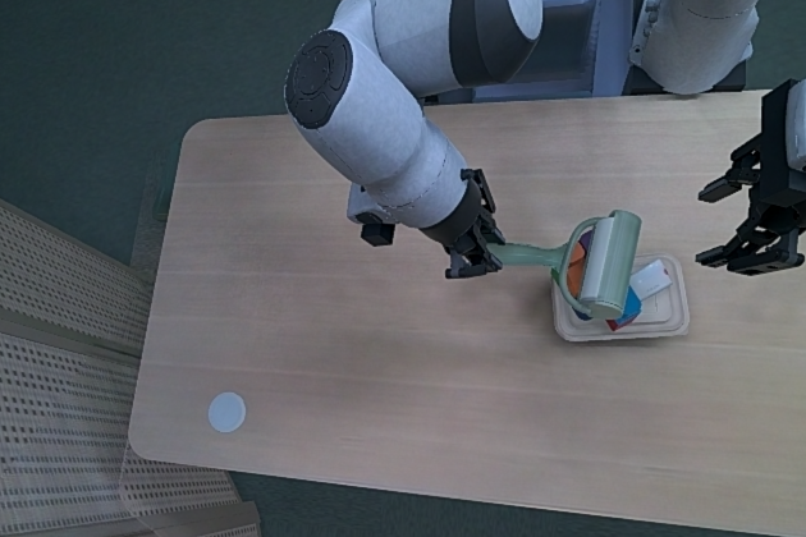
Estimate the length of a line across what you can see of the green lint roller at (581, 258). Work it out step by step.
Real size ≈ 15.0 cm
Endpoints: (505, 242), (631, 269)
Size in pixels = sqrt((631 - 505)^2 + (269 - 242)^2) = 129 px
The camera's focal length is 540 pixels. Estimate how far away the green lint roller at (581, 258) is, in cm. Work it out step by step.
Distance = focal length * real size / size in pixels = 540 * 15.0 / 129 = 62.8 cm
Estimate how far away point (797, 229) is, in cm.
47.5
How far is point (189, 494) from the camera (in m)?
1.38
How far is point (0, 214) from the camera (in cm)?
133.6
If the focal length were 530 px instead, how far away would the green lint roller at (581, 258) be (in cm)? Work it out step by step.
Distance = focal length * real size / size in pixels = 530 * 15.0 / 129 = 61.6 cm
